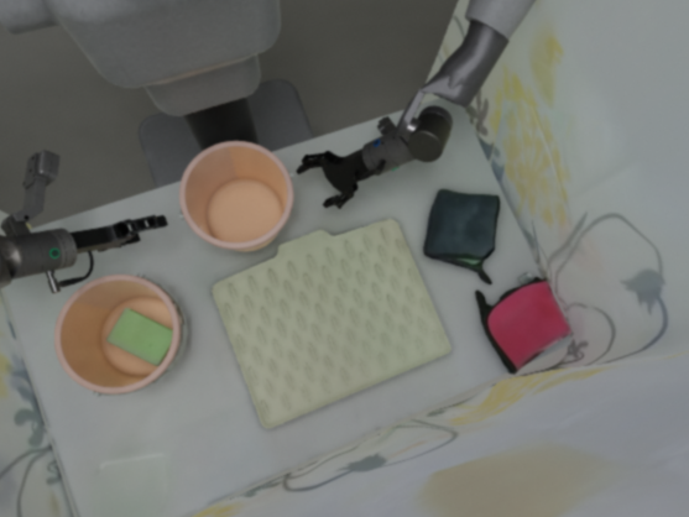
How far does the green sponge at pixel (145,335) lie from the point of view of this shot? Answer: I'd say 110.2 cm.
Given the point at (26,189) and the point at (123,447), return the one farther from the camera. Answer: The point at (123,447) is deeper.
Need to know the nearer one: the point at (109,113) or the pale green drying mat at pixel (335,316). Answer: I'd say the pale green drying mat at pixel (335,316).
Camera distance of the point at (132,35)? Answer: Maybe 70.4 cm.
